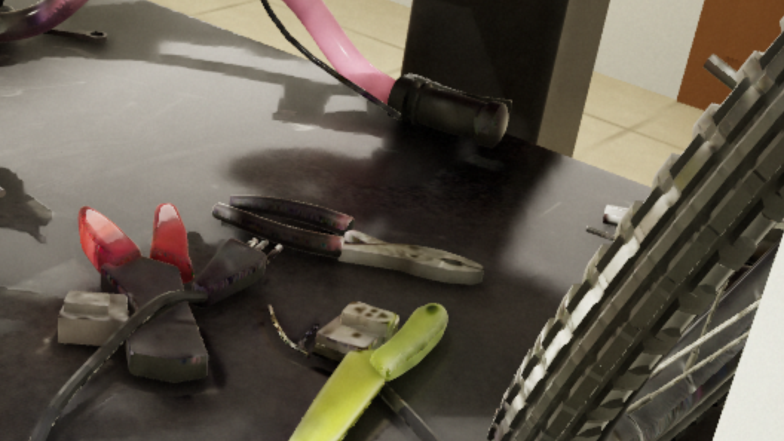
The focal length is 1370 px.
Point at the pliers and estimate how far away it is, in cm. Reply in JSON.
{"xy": [420, 260], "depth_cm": 83.6}
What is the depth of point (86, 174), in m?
0.92
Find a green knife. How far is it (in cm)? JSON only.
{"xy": [429, 325], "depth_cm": 75.2}
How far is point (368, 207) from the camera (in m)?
0.92
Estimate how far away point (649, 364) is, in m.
0.44
